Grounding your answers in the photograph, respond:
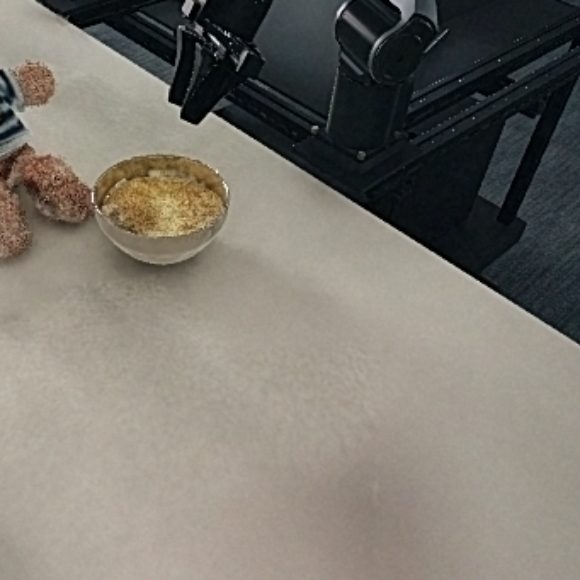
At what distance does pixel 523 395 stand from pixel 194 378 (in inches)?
11.73

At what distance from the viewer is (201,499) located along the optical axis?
0.527 metres

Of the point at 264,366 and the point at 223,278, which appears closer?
the point at 264,366

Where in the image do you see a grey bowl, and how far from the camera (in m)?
(160,250), 0.643 m

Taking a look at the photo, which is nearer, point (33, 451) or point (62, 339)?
point (33, 451)

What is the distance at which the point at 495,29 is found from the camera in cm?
121.4

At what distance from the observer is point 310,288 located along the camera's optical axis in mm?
705

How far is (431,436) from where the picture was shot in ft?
1.953

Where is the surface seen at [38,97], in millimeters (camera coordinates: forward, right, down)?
(747, -284, -217)

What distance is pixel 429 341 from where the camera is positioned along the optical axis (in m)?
0.673

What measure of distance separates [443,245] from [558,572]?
1.104 meters

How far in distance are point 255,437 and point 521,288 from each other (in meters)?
1.454

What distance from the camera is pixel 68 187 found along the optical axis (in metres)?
0.717

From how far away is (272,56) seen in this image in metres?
1.063

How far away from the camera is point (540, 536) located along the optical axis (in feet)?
1.782

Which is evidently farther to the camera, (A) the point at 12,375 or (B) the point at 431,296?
(B) the point at 431,296

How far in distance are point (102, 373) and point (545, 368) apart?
41.2cm

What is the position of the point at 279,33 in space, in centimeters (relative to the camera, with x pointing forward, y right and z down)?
(112.4, -1.9, -42.3)
